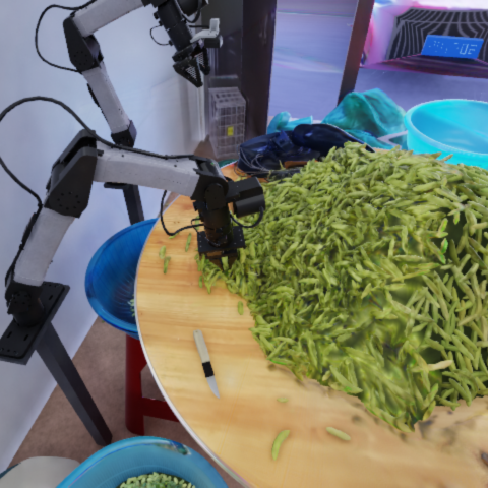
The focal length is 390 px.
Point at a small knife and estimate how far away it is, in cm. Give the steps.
Position in the image: (203, 354)
Endpoints: (196, 330), (216, 397)
Span in the image = sqrt((216 - 196)^2 + (397 - 330)^2) = 70 px
True span ≈ 14.9 cm
Distance from the camera = focal length * true span / span in the image = 390 * 14.9 / 70 = 83.0 cm
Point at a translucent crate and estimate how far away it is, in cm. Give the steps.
Position in the image: (220, 99)
Endpoints: (226, 87), (228, 156)
Span in the image = sqrt((228 - 226)^2 + (156 - 87)^2) = 69 px
True span ≈ 45.6 cm
Distance from the camera = focal length * true span / span in the image = 390 * 45.6 / 69 = 257.7 cm
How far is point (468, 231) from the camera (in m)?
0.741
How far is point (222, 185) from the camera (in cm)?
70.8
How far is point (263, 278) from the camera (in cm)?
90.6
